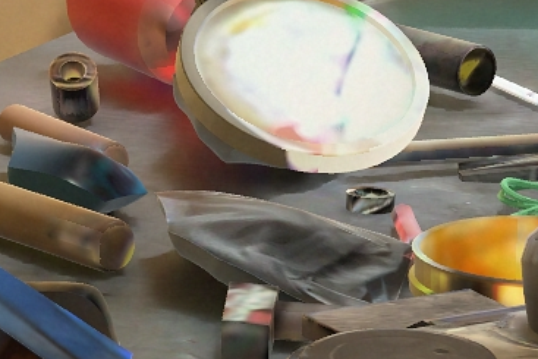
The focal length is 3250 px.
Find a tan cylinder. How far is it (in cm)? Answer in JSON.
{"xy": [50, 230], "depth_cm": 172.6}
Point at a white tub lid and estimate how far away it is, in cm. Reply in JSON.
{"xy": [299, 54], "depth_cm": 141.0}
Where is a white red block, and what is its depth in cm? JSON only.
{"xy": [244, 337], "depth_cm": 156.5}
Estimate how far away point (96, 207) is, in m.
1.784
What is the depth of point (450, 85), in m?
2.120
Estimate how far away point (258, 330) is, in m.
1.562
